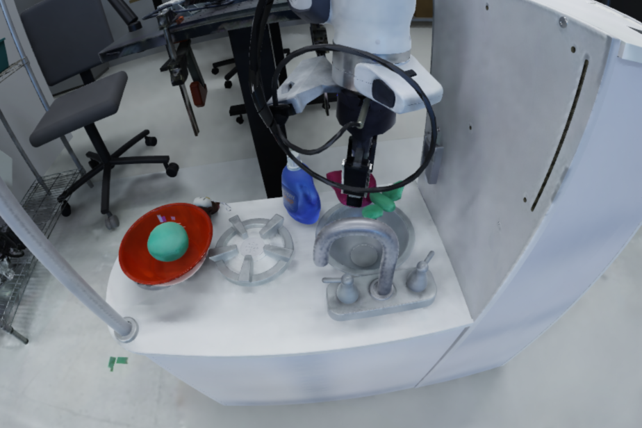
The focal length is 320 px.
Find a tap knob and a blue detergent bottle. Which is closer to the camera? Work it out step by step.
Tap knob: pixel (349, 295), depth ≈ 39.3 cm
Blue detergent bottle: pixel (306, 201), depth ≈ 51.4 cm
Comparison: 39.3 < 51.4
Closer to the camera: tap knob
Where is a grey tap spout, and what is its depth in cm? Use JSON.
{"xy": [359, 222], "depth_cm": 32.3}
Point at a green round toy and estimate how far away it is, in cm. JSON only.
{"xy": [172, 238], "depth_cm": 45.8}
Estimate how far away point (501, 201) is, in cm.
29.4
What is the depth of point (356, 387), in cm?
56.9
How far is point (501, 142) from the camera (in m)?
0.281
